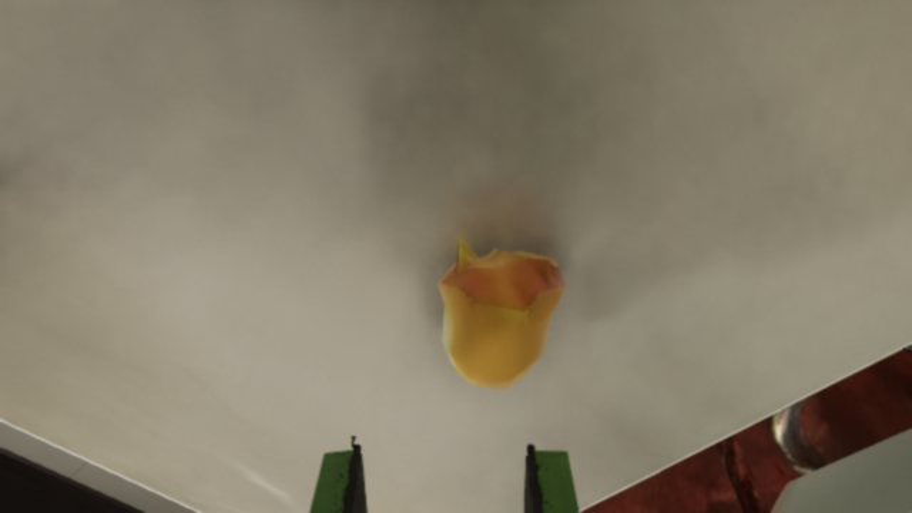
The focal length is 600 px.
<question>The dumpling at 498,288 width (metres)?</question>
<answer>0.028 meters</answer>
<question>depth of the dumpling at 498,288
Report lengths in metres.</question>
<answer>0.145 meters</answer>
